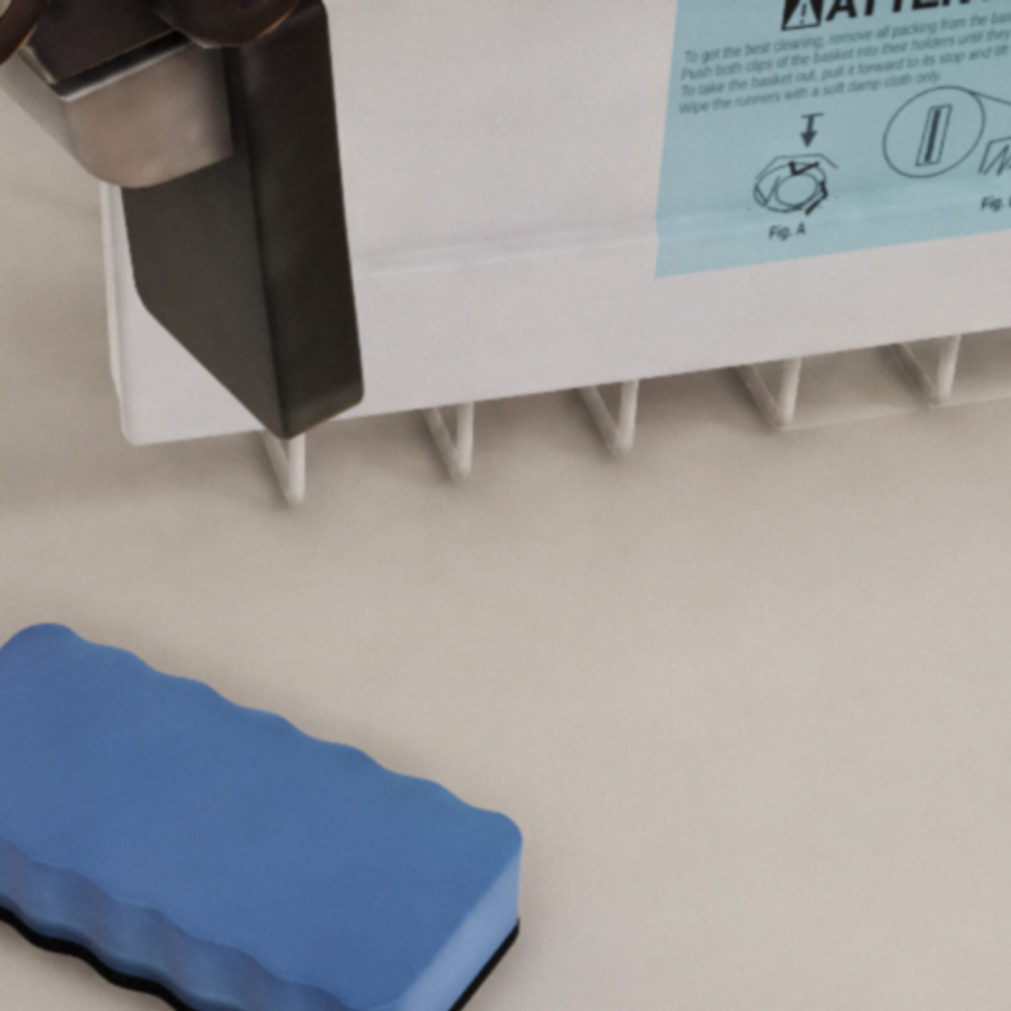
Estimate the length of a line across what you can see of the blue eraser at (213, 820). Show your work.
True size ≈ 5.6 cm
Edge pixels: (133, 991), (265, 710)
Size in the image = √((265 - 133)² + (991 - 710)²) = 310 px
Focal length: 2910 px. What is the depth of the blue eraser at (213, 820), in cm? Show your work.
Distance = focal length × true size / size in the image = 2910 × 5.6 / 310 = 52.6 cm
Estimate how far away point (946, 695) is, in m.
0.551
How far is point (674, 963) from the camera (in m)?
0.501
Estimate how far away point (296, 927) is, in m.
0.479
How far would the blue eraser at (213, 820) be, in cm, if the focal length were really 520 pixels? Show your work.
Distance = focal length × true size / size in the image = 520 × 5.6 / 310 = 9.4 cm
